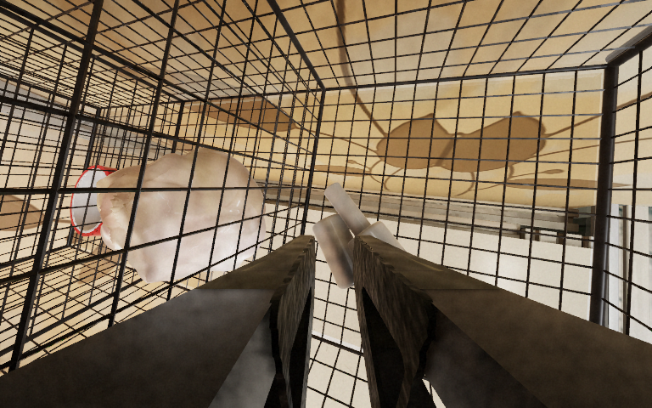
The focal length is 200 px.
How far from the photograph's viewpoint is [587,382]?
14mm

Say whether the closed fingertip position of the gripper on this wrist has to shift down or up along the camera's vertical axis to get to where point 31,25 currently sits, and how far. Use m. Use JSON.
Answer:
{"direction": "up", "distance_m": 0.097}

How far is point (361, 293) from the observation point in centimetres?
5.9

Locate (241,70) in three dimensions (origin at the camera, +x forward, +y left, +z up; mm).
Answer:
(105, 45, 70)

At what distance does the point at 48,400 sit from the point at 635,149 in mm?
131

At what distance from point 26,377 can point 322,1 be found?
0.093m

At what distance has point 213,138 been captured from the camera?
13.8 cm

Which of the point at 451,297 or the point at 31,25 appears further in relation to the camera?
the point at 31,25

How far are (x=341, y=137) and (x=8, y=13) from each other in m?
0.150

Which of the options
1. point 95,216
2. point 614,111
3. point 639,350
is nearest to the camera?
point 639,350

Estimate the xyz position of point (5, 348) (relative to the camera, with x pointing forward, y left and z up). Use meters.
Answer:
(0.092, 0.149, -0.067)

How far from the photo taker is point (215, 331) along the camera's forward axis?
1.9 centimetres

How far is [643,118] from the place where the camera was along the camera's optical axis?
0.128 m

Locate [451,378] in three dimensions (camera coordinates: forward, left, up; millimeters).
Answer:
(21, -13, -18)

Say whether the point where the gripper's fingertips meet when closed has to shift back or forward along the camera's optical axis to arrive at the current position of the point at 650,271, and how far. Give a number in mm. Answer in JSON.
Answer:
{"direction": "forward", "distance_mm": 202}

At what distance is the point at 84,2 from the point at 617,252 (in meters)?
0.572

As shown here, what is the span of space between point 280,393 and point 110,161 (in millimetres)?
244

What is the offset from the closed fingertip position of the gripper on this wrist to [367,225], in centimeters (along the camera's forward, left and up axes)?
(1.0, -1.5, 0.8)

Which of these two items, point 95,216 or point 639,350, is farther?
point 95,216

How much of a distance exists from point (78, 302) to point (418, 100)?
0.225 metres

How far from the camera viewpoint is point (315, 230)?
3.56 inches

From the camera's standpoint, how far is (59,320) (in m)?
0.108

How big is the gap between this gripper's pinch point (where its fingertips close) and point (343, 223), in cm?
1.8

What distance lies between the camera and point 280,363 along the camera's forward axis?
2.6cm

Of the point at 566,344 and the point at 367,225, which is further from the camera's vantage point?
the point at 367,225

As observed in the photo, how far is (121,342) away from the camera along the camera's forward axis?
1.7 cm

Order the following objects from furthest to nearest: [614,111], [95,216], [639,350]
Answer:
[95,216] → [614,111] → [639,350]
